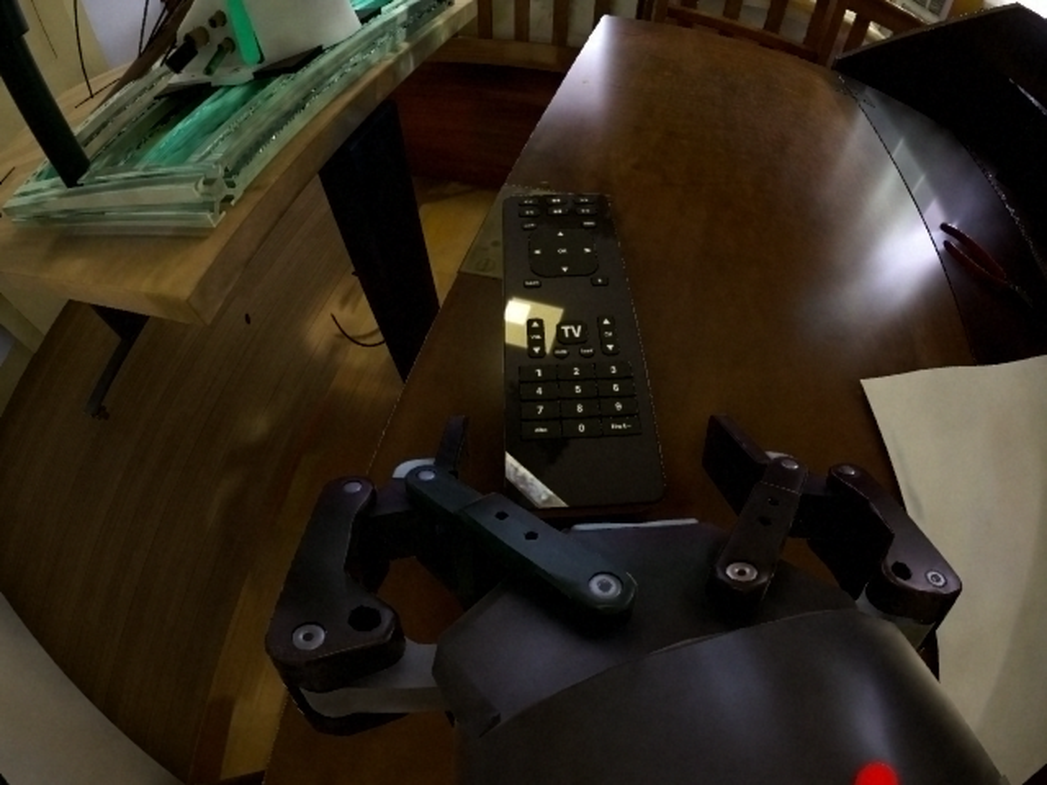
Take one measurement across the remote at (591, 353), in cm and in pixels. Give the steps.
Actual span ≈ 5.4 cm
Opposite edges: (504, 357), (642, 352)
Span in pixels = √((642 - 504)² + (357 - 352)²) = 138 px
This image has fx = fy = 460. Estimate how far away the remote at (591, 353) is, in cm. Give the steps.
Distance from the camera = focal length × actual span / span in pixels = 460 × 5.4 / 138 = 18.0 cm
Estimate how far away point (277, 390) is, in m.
1.101
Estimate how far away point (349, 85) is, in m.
0.343
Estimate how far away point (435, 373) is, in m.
0.207
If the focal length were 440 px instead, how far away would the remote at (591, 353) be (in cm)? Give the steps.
Distance from the camera = focal length × actual span / span in pixels = 440 × 5.4 / 138 = 17.2 cm
